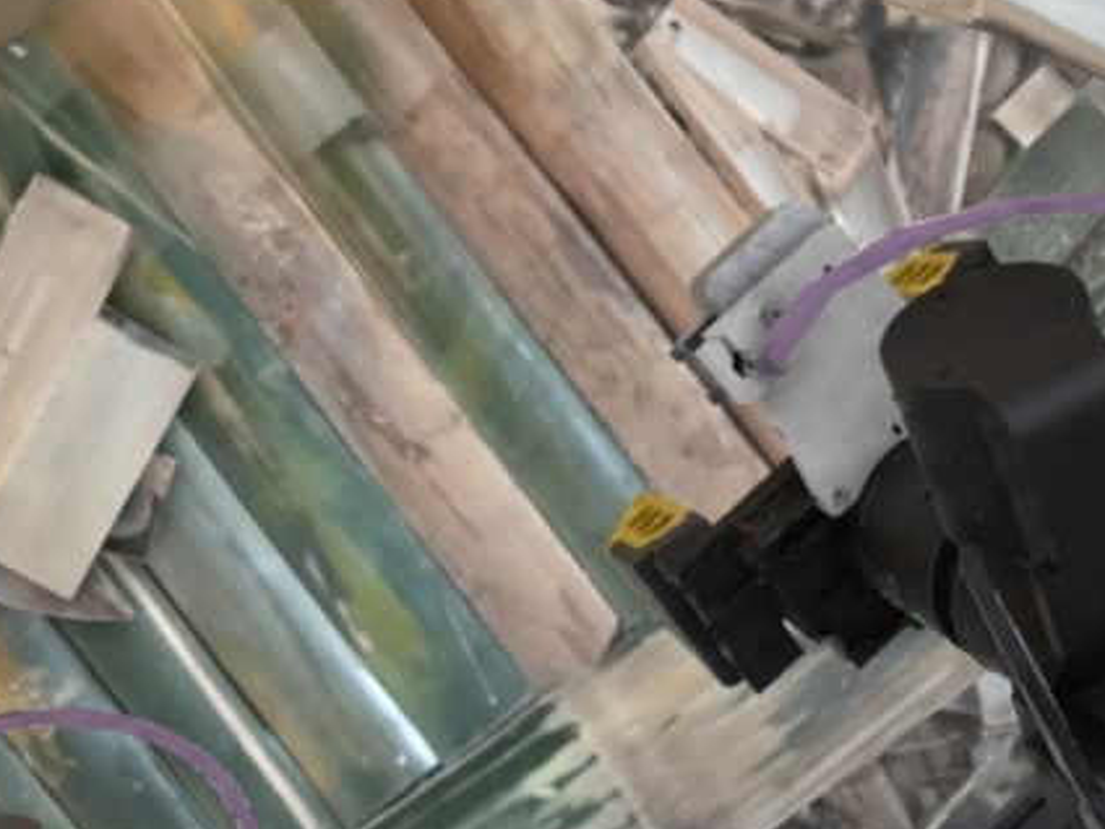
Query: For my lab report, what is the width of the pale bamboo offcut? [metres]
Result: about 0.05 m
Query: Please tell me how long the pale bamboo offcut is. [metres]
Result: about 0.12 m
Query: What depth does the camera see the pale bamboo offcut at? [metres]
Result: about 1.30 m
